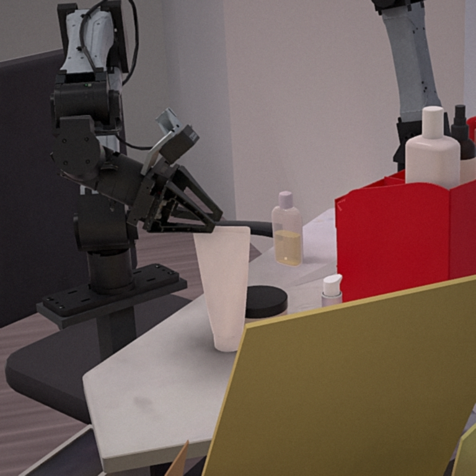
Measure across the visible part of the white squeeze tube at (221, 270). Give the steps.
True size: about 14.5 cm
Opposite edges: (221, 226), (221, 336)
Size in pixels = 336 - 226 = 110 px
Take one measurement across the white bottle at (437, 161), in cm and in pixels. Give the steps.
True size: about 6.6 cm
Opposite edges: (405, 161), (459, 162)
Size in pixels = sqrt((459 - 405)^2 + (162 - 161)^2) = 54 px
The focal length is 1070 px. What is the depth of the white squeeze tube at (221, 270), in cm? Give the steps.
Distance = focal length * true size / size in pixels = 1070 * 14.5 / 110 = 141.0 cm
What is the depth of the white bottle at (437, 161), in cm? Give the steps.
Distance = focal length * true size / size in pixels = 1070 * 6.6 / 54 = 130.8 cm
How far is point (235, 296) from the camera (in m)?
1.367
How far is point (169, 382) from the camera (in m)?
1.323
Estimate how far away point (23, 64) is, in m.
2.045
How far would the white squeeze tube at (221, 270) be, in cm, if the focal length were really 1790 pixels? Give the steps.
Distance = focal length * true size / size in pixels = 1790 * 14.5 / 110 = 236.0 cm
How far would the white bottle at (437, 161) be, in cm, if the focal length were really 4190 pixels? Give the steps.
Distance = focal length * true size / size in pixels = 4190 * 6.6 / 54 = 512.1 cm
